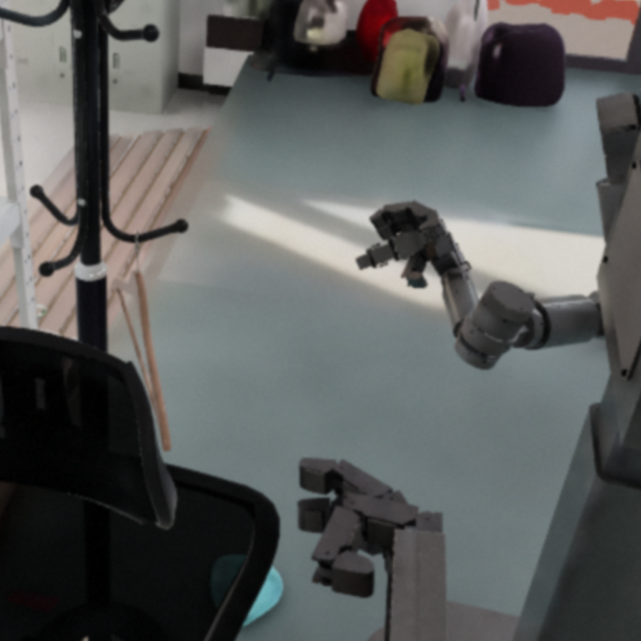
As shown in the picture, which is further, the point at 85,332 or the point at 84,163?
the point at 85,332

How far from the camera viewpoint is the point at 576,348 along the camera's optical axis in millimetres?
3058

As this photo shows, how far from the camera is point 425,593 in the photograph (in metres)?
0.59

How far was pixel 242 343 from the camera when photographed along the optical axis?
2901mm

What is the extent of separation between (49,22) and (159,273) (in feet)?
6.79

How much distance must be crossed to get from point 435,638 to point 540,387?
239.3 centimetres

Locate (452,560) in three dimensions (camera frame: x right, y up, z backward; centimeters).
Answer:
(31.3, -57.7, -228.2)

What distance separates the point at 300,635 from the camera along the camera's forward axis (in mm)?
2059

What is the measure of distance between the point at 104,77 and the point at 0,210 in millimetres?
863

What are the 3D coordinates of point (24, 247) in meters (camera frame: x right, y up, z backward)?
(-0.681, 0.168, -2.052)

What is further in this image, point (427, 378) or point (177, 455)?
point (427, 378)

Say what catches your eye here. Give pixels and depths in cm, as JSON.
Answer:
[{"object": "black office chair", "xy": [19, 496], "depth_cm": 102.2}, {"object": "light brown clothes hanger", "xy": [135, 285], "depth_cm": 139.8}]

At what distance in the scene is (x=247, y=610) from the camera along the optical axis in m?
1.03

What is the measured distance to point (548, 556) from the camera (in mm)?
1242

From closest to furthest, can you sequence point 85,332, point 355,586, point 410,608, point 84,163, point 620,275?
1. point 410,608
2. point 355,586
3. point 620,275
4. point 84,163
5. point 85,332

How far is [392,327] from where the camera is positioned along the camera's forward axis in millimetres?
3056

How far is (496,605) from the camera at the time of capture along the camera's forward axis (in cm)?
218.9

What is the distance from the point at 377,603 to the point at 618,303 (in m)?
1.34
